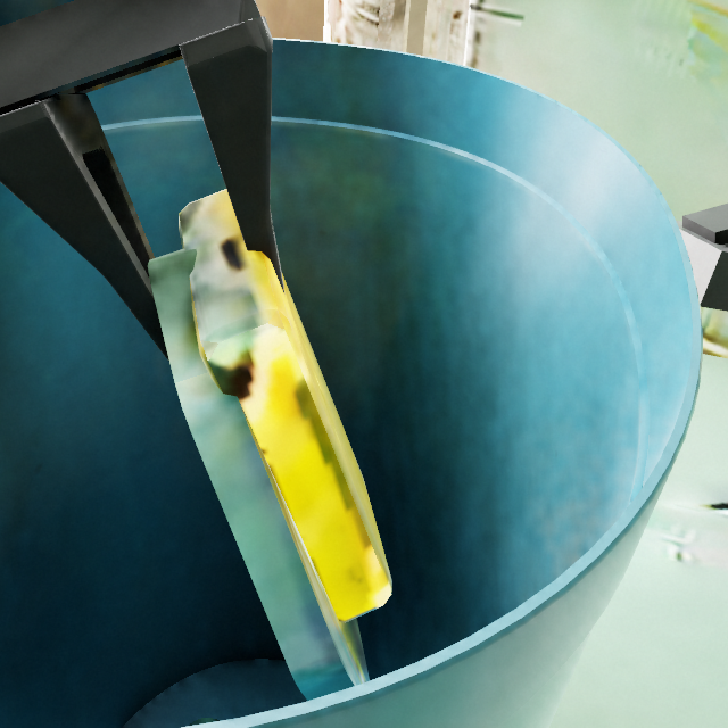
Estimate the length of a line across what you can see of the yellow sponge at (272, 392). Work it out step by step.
Actual size ≈ 12.4 cm
Edges: (196, 200), (360, 615)
Size in the image = √((360 - 196)² + (615 - 200)²) = 446 px
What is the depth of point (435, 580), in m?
0.406
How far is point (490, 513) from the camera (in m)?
0.363
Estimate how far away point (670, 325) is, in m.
0.231
